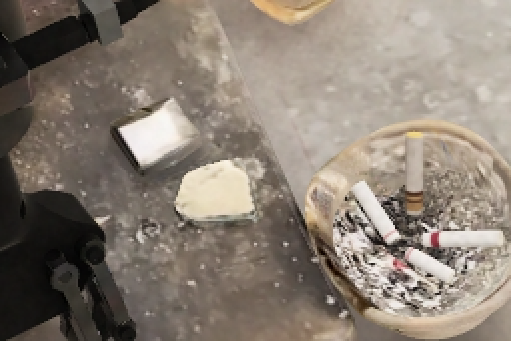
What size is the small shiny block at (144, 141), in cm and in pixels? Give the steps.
Real size ~ 3.1 cm
Edges: (121, 153), (189, 119)
Size in the image = sqrt((189 - 121)**2 + (153 - 119)**2) = 76 px
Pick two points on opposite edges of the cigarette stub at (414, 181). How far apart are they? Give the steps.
Real size ~ 3.6 cm
Edges: (414, 131), (414, 217)
Size in the image = 217 - 131 = 86 px
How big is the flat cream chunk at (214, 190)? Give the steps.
Real size ~ 2.9 cm
Edges: (178, 194), (249, 187)
Size in the image = sqrt((249 - 178)**2 + (194 - 187)**2) = 71 px
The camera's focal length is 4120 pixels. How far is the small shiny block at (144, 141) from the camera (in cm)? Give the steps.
Depth = focal length * real size / size in the image = 4120 * 3.1 / 76 = 168.1 cm
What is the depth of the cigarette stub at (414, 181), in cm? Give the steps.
Depth = focal length * real size / size in the image = 4120 * 3.6 / 86 = 172.5 cm
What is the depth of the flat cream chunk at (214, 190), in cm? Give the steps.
Depth = focal length * real size / size in the image = 4120 * 2.9 / 71 = 168.3 cm
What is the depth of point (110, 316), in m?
1.495
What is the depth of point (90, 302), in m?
1.517
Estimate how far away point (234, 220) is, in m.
1.659
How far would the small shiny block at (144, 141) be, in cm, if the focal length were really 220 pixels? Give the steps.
Depth = focal length * real size / size in the image = 220 * 3.1 / 76 = 9.0 cm
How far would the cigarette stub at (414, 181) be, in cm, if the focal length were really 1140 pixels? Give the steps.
Depth = focal length * real size / size in the image = 1140 * 3.6 / 86 = 47.7 cm
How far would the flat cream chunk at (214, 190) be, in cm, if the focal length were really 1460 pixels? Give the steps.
Depth = focal length * real size / size in the image = 1460 * 2.9 / 71 = 59.6 cm
